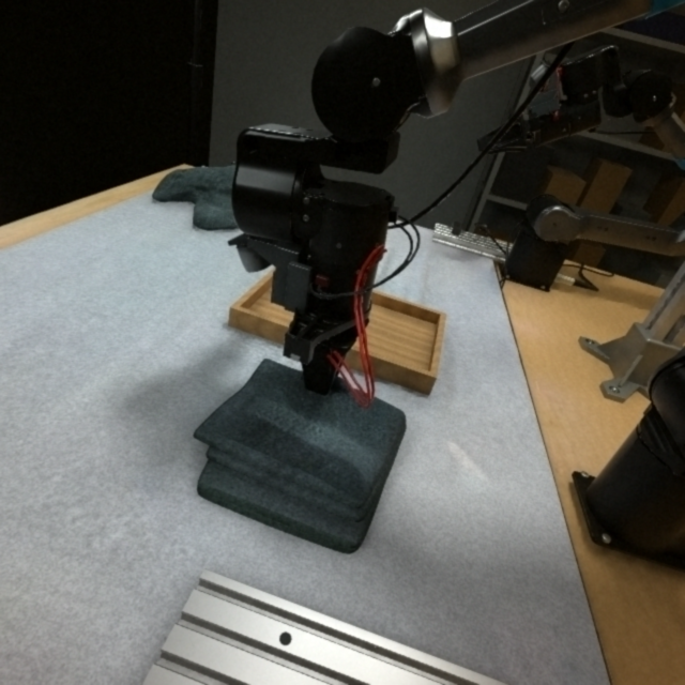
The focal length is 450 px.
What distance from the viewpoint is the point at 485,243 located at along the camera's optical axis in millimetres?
955

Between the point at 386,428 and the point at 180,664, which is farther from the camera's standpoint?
the point at 386,428

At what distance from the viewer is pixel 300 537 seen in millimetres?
322

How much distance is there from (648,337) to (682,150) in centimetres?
36.6

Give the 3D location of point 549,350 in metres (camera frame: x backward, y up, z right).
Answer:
(-0.665, -0.012, 0.304)

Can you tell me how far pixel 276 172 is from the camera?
1.006 feet

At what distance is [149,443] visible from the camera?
36.2 cm

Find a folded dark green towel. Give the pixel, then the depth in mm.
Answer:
(333, 453), 371 mm

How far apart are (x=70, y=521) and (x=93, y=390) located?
0.13m

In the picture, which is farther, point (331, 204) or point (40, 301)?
point (40, 301)

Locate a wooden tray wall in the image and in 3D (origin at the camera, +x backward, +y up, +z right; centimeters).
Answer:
(391, 371), at (-49.2, -3.2, 5.3)

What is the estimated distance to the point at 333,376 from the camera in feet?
1.28

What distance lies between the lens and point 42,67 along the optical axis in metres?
1.70

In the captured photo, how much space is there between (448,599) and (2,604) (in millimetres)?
269

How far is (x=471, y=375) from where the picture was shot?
0.55 m

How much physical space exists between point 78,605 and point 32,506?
0.08m

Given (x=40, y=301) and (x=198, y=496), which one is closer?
(x=198, y=496)

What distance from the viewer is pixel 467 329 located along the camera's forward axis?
0.65 meters

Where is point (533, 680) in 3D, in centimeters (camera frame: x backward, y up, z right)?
(-27.9, -20.8, 11.8)
